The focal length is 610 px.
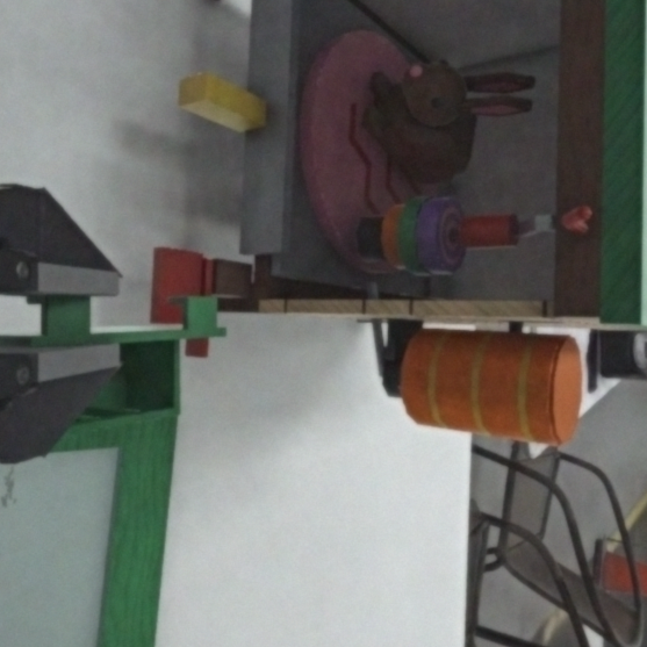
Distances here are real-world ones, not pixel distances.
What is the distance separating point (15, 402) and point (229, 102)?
0.176 meters

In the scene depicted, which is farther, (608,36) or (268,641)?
(268,641)

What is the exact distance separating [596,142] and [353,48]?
16.3 cm

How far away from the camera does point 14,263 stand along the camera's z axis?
0.126 metres

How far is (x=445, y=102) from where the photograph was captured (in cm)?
28.4

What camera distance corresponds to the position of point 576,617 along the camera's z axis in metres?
1.476

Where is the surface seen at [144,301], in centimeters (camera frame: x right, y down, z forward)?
(-8.6, -1.1, 29.9)

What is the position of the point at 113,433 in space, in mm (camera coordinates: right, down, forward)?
(-95, 50, 283)

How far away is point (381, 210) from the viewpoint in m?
0.329

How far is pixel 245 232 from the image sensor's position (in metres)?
0.284

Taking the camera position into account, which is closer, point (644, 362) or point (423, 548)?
point (423, 548)

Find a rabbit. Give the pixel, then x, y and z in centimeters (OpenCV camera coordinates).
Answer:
[410,113], at (4.5, -10.8, 30.5)

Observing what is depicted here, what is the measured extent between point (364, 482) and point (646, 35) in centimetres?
35.6

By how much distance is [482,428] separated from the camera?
25.7cm

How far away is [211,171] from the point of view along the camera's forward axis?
0.330m

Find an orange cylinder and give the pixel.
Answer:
(433,393)

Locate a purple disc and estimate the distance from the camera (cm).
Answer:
[438,223], 26.3 cm

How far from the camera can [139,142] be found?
0.965ft

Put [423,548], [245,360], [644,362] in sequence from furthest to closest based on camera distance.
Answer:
[644,362] → [423,548] → [245,360]

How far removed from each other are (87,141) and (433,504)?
0.423 metres
